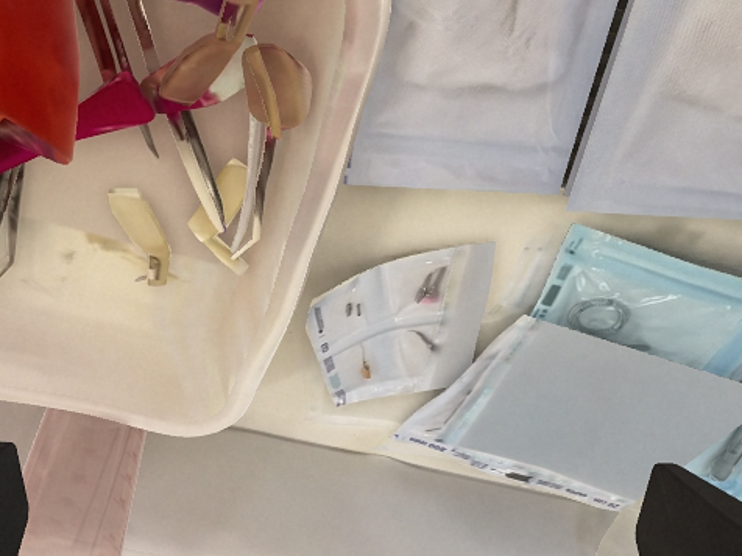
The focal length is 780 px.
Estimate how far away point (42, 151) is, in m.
0.318
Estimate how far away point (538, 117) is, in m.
0.327
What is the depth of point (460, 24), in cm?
29.0
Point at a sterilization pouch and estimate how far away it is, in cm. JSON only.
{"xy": [493, 421], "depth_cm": 49.7}
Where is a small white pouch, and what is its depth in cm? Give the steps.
Location: (432, 324)
Edge pixels: (312, 342), (484, 310)
Apparent size = sqrt((484 - 312)^2 + (342 - 310)^2) = 175 px
Real size ≈ 9.9 cm
Depth = focal length * real size / apparent size = 780 * 9.9 / 175 = 44.1 cm
